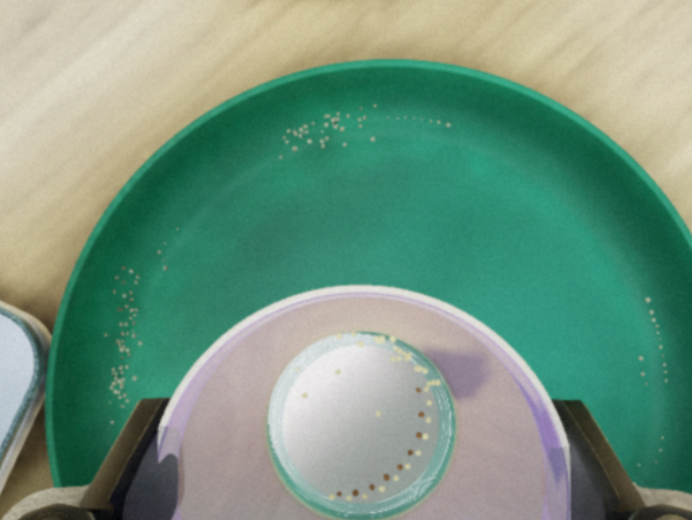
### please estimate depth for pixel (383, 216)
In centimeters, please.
approx. 22.0 cm

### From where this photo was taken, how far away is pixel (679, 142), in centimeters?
approx. 22.1 cm

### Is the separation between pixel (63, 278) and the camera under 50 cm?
yes

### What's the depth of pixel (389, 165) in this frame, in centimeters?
approx. 22.1 cm

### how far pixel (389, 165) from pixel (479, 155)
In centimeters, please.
approx. 2.7 cm

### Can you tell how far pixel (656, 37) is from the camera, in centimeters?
approx. 22.3 cm

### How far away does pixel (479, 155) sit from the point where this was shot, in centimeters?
approx. 22.0 cm

